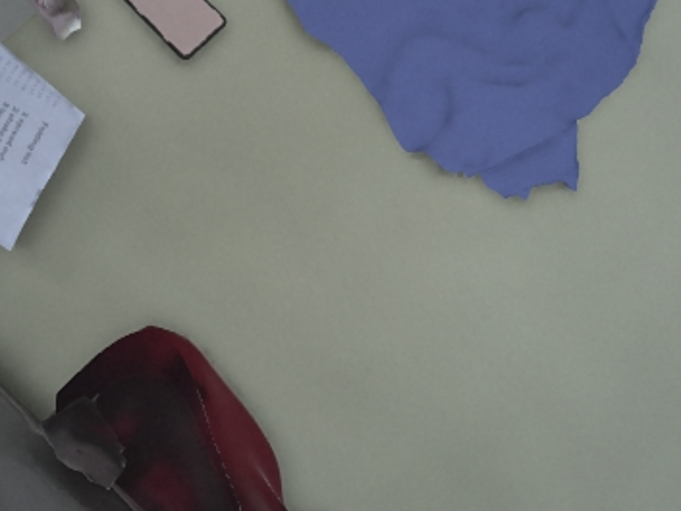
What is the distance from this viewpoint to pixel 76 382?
0.555 m

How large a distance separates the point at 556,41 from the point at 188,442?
696 millimetres

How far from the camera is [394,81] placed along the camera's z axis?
0.758 meters

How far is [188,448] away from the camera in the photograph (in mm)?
545

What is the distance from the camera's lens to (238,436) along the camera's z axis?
1.972 ft

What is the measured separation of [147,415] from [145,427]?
0.039 ft

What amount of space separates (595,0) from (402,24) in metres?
0.329

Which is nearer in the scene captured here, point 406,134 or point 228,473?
point 228,473

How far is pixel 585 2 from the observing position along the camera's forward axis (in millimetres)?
864

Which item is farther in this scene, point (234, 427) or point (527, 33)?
point (527, 33)

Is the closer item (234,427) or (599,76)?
(234,427)

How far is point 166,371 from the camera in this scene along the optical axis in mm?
589

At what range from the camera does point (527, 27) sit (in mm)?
823

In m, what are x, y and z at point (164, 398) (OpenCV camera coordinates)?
(-0.158, 0.134, 0.573)

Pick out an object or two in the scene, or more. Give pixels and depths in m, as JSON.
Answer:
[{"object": "dark red bag", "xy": [126, 415], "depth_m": 0.555}]

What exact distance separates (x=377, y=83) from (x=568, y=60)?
291 millimetres

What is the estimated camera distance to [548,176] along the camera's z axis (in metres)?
0.798

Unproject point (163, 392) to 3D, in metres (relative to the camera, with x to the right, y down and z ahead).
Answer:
(-0.161, 0.129, 0.577)
